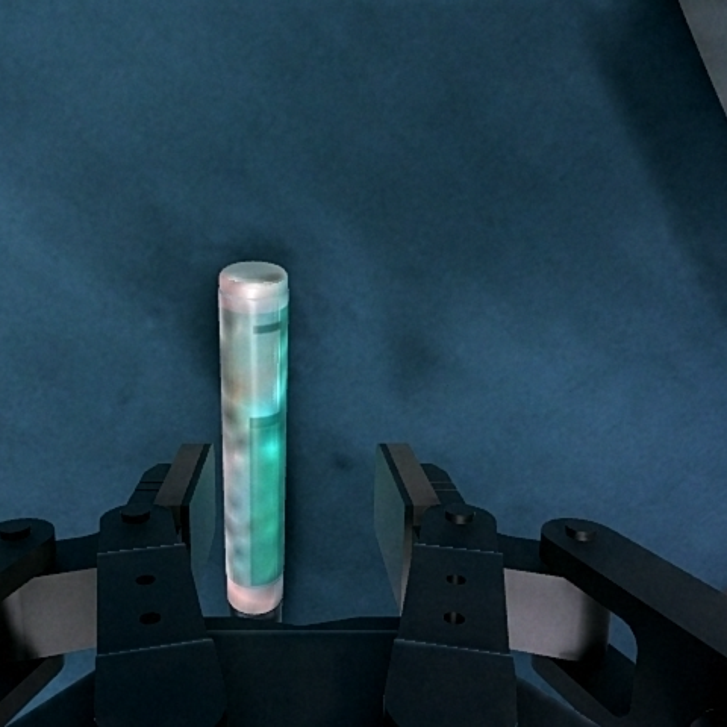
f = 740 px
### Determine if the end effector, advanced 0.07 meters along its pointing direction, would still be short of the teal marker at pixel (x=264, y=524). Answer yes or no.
No

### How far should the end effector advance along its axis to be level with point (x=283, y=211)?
Approx. 0.029 meters.

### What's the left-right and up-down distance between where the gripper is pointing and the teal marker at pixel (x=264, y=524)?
0.008 meters to the left and 0.022 meters down should do it.

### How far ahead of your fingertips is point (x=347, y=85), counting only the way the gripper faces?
That'd be 0.023 meters.

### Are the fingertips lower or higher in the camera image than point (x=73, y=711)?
In the camera image, the fingertips appear higher than point (x=73, y=711).

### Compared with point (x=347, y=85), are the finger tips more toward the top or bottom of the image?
The finger tips are nearer the bottom of the image than point (x=347, y=85).

